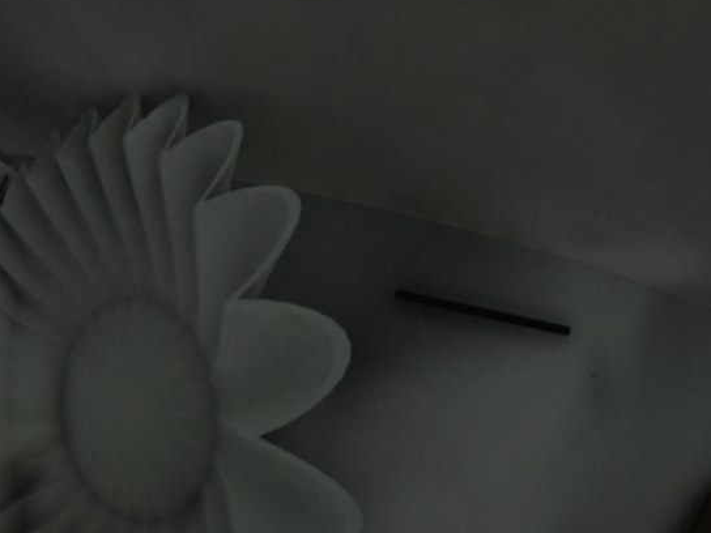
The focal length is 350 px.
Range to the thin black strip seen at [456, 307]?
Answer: The thin black strip seen at [456, 307] sits 0.110 m from the camera.
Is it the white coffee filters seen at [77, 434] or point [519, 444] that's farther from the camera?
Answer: Between the white coffee filters seen at [77, 434] and point [519, 444], the more distant from the lens is the white coffee filters seen at [77, 434].
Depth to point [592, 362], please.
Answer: Measured from the camera, point [592, 362] is 0.098 m away.
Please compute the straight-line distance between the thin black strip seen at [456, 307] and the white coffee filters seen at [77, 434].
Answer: Between the thin black strip seen at [456, 307] and the white coffee filters seen at [77, 434], the distance is 0.176 m.
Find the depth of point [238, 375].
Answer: The depth at point [238, 375] is 0.090 m.
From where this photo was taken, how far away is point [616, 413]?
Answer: The image puts point [616, 413] at a depth of 0.090 m.
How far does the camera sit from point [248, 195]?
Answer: The depth of point [248, 195] is 0.069 m.
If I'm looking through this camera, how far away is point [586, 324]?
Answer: Relative to the camera, point [586, 324] sits at a depth of 0.102 m.
